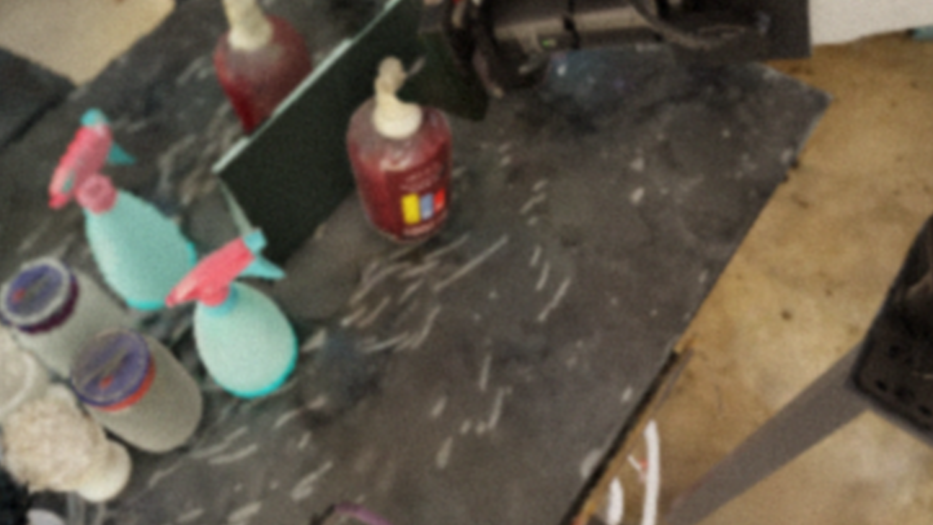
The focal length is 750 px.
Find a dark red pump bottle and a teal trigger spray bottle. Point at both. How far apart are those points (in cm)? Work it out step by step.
Dark red pump bottle: at (414, 146), depth ≈ 67.5 cm
Teal trigger spray bottle: at (246, 365), depth ≈ 66.0 cm
Offset in the image plane ≈ 24.4 cm
Depth offset = 67.5 − 66.0 = 1.5 cm
Straight-line distance = √(offset in the image plane² + depth offset²) = √(24.4² + 1.5²) = 24.4 cm
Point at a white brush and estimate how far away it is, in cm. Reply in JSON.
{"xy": [65, 443], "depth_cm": 56.4}
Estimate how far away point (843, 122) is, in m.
1.998
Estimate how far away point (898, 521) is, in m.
1.468
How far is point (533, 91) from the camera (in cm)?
88.9
